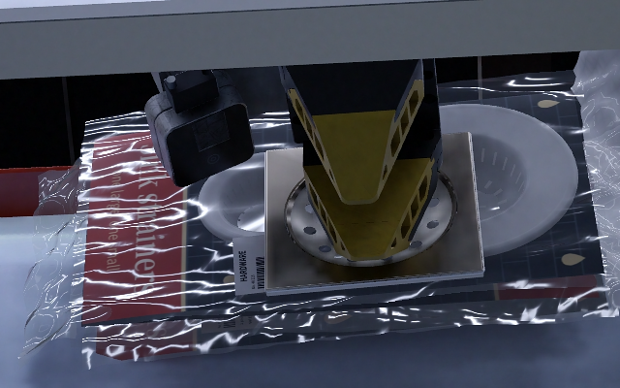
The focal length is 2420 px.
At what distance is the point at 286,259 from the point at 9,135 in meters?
1.58

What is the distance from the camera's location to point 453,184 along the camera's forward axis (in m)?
1.12

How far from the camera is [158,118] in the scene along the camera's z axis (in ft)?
3.56

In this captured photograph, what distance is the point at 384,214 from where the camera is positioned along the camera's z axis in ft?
3.53

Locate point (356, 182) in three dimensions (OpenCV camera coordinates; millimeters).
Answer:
(20, -5, 1029)

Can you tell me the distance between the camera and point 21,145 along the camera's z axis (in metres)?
2.65

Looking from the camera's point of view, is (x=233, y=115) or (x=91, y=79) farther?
(x=91, y=79)

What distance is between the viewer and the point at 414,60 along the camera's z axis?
104.3cm

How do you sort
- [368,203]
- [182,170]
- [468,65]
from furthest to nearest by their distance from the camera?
[468,65], [182,170], [368,203]

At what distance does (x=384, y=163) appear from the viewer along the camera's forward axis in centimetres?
102.9

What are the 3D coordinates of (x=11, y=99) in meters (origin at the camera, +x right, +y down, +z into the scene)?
(-0.324, -0.102, 2.622)

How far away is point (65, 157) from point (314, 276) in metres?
1.59

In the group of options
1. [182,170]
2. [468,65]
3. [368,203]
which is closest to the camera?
[368,203]

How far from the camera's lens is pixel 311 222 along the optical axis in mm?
1123

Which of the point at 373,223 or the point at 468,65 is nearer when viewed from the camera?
the point at 373,223

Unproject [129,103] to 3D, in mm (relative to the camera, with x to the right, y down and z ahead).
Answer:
(-196, -98, 2624)

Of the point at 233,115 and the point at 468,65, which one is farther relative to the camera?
the point at 468,65

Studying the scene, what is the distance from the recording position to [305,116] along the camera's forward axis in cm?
104.7

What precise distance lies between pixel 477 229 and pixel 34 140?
1.59 metres

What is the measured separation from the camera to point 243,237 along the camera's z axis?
1.12 m

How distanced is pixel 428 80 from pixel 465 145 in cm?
6.8

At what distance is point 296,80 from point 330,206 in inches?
2.70

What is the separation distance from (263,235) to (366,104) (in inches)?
4.46
